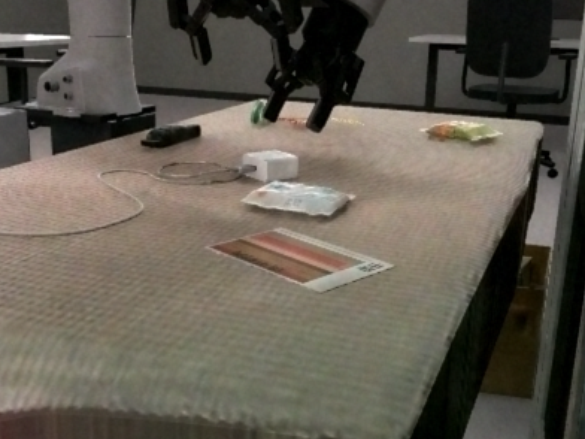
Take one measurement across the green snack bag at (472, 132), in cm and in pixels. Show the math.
Real size ≈ 10.9 cm
Opposite edges: (429, 127), (496, 135)
Size in pixels = √((496 - 429)² + (135 - 127)²) = 67 px
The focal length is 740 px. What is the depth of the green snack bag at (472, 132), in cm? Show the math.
Depth = focal length · real size / size in pixels = 740 · 10.9 / 67 = 120.4 cm
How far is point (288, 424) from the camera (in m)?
0.393
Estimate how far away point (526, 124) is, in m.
1.398
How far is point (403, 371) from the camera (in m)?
0.441
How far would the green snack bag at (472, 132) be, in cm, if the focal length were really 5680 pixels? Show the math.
Depth = focal length · real size / size in pixels = 5680 · 10.9 / 67 = 924.1 cm
